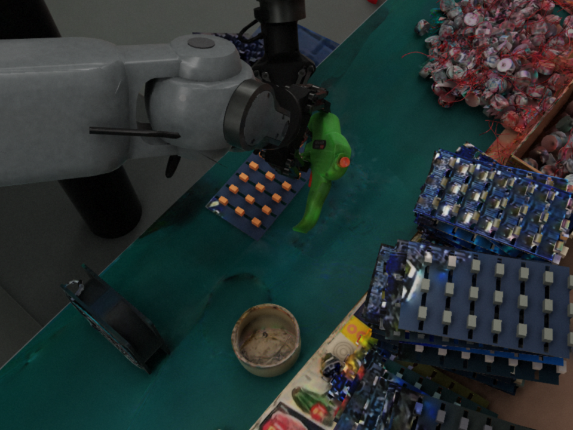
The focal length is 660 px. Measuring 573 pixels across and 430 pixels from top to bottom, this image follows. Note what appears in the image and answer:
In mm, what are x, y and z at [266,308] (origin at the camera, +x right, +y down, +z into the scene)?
(-26, 119, 839)

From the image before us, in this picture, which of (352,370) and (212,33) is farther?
(212,33)

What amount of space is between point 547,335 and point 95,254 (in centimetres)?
107.8

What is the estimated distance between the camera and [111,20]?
7.047 feet

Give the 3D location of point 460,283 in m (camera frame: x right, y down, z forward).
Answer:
(0.177, 0.070, 0.673)

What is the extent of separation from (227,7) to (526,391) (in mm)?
1696

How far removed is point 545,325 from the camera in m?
0.66

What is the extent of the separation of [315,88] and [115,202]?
2.397 feet

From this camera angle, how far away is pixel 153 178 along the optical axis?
1.56 m

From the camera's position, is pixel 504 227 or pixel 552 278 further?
pixel 504 227

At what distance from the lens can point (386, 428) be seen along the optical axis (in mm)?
710

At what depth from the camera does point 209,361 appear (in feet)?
2.79

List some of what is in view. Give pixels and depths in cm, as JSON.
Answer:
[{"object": "blue board panel", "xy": [516, 207], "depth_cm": 78.0}, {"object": "green soldering gun", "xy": [324, 154], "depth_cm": 78.4}, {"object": "round container", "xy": [270, 345], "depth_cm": 85.0}, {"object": "black square fan", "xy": [125, 335], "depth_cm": 76.3}]

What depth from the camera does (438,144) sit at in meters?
0.99

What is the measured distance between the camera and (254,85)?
52.4cm

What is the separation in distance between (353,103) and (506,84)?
22.9 centimetres

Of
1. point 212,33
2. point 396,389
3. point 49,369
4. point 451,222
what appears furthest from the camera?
point 212,33

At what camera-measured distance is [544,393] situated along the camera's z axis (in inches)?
31.23
